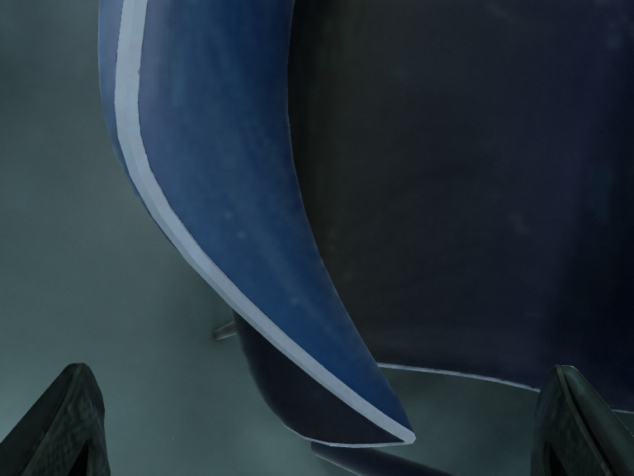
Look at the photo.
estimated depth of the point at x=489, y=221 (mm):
577
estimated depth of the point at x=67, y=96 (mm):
952
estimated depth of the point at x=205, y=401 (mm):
939
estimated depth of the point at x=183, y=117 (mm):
197
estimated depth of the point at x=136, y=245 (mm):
946
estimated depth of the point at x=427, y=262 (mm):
569
